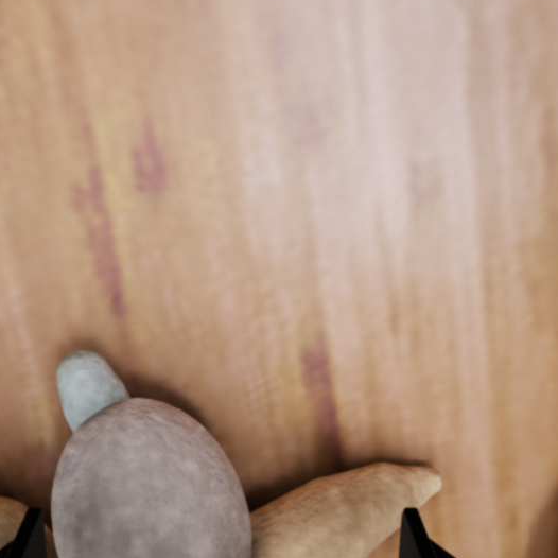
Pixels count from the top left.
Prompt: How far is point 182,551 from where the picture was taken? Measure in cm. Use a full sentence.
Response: Along the camera's viewing axis, point 182,551 is 15.0cm out.

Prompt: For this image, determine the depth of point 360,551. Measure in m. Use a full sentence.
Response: Point 360,551 sits 0.174m from the camera.

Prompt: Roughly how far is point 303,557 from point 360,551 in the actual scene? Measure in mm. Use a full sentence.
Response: A straight line from point 303,557 to point 360,551 would be 13mm long.

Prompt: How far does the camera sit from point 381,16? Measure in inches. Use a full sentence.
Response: Along the camera's viewing axis, point 381,16 is 6.5in out.

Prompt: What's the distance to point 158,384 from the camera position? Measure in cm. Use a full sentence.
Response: From the lens, point 158,384 is about 18.4cm away.

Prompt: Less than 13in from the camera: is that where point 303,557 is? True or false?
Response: True

